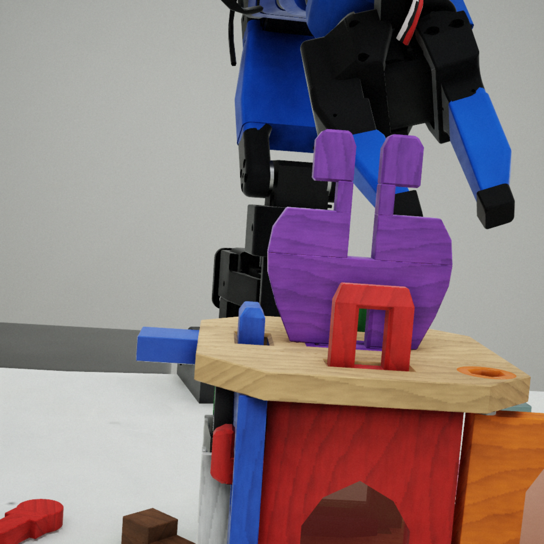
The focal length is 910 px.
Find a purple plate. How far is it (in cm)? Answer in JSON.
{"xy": [425, 267], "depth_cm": 25.6}
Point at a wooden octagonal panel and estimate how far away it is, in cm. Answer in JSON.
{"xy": [482, 375], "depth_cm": 23.0}
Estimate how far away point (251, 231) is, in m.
0.52
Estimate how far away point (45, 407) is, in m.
0.50
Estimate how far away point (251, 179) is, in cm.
51.2
